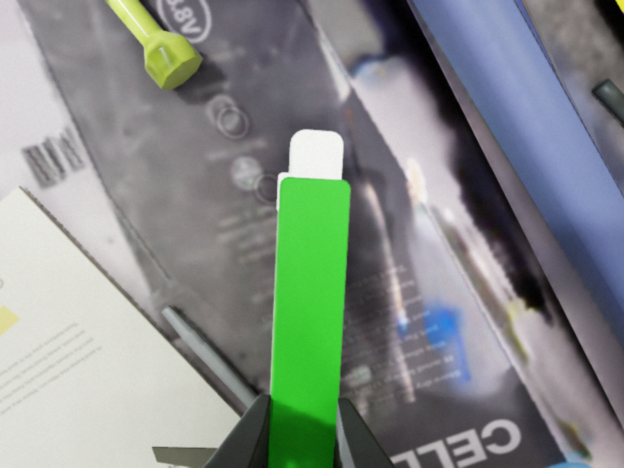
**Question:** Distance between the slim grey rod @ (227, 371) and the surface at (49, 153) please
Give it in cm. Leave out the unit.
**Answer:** 8.1

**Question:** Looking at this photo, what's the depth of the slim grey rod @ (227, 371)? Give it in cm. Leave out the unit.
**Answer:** 12.7

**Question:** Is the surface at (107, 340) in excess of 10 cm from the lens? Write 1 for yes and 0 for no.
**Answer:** 1

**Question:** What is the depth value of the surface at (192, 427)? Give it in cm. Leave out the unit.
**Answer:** 13.1

